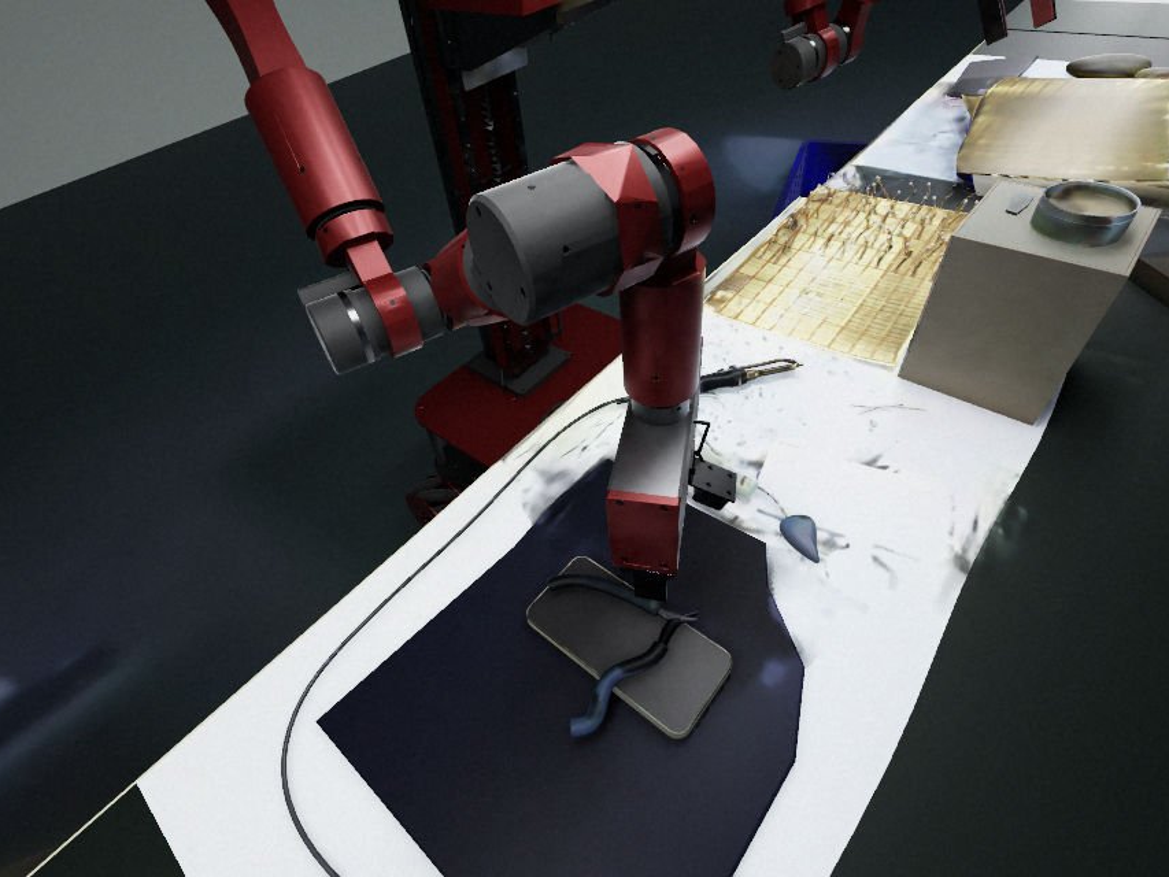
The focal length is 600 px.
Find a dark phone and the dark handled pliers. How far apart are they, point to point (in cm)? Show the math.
Dark phone: at (591, 632), depth ≈ 50.0 cm
Dark handled pliers: at (629, 666), depth ≈ 46.8 cm
Gap across the image ≈ 3.3 cm
Depth gap = 50.0 - 46.8 = 3.2 cm
Straight-line distance = sqrt(gap across the image^2 + depth gap^2) = sqrt(3.3^2 + 3.2^2) = 4.6 cm
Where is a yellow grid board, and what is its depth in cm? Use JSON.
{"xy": [832, 267], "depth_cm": 85.4}
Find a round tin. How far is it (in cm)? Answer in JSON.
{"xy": [1101, 225], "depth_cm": 51.0}
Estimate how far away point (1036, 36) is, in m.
1.421
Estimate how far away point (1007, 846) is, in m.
0.387
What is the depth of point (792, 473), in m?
0.612
